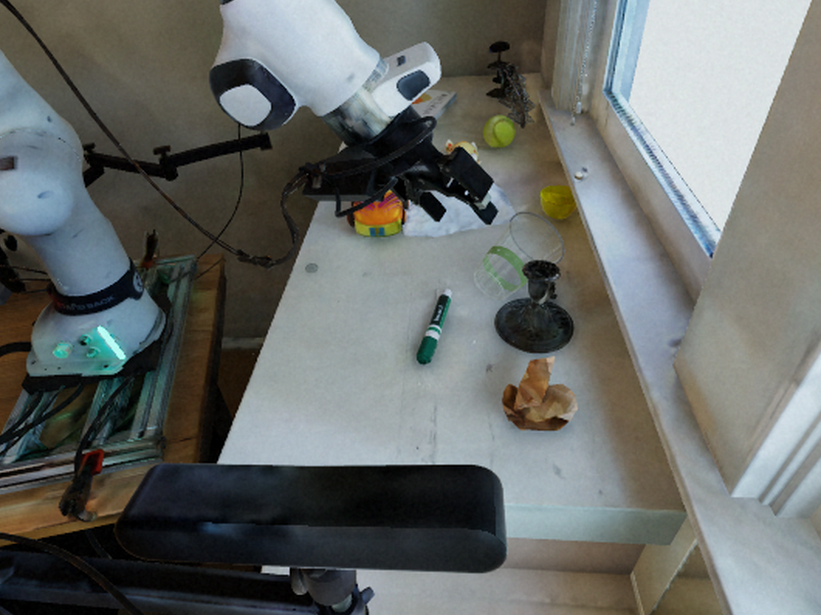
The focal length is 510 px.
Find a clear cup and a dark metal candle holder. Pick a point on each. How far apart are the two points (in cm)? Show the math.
Clear cup: at (525, 240), depth ≈ 66.3 cm
Dark metal candle holder: at (515, 318), depth ≈ 63.5 cm
Difference in the image plane ≈ 9.9 cm
Depth difference = 66.3 - 63.5 = 2.8 cm
Total distance = √(difference in the image plane² + depth difference²) = √(9.9² + 2.8²) = 10.3 cm
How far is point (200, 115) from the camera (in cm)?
151.1
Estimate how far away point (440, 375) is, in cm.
58.7
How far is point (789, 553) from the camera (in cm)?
35.7
